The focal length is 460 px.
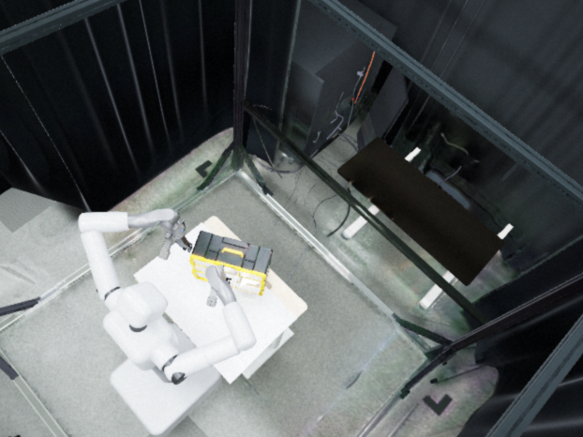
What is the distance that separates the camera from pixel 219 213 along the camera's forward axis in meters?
3.617

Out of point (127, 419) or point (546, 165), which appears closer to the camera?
point (546, 165)

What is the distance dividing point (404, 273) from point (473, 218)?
79.1 cm

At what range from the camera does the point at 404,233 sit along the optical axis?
3.731 m

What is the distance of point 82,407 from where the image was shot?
2872 mm

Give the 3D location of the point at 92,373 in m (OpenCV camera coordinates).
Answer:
(-1.286, 1.002, 2.969)

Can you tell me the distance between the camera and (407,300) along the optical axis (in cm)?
346.6

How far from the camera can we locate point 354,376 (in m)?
3.160

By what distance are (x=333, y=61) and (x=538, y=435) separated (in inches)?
97.72

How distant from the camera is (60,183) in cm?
328.4

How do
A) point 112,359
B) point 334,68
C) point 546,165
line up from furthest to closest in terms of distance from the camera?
point 334,68 > point 112,359 > point 546,165

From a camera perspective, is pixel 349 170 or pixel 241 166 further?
pixel 241 166

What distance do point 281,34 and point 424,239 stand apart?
1.516m

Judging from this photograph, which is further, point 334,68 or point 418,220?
point 334,68

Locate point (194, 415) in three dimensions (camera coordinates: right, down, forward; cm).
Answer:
(-61.8, 125.7, 292.6)

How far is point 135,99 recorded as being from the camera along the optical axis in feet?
9.627

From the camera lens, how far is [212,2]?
2886 mm

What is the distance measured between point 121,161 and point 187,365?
196.5 cm

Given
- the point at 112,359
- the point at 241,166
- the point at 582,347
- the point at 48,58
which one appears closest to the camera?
the point at 582,347

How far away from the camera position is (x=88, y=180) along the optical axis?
3190 millimetres

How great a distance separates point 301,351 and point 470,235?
4.497 feet

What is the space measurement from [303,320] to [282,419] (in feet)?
2.208

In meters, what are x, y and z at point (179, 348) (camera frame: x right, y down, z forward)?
(-0.694, 0.806, 2.851)
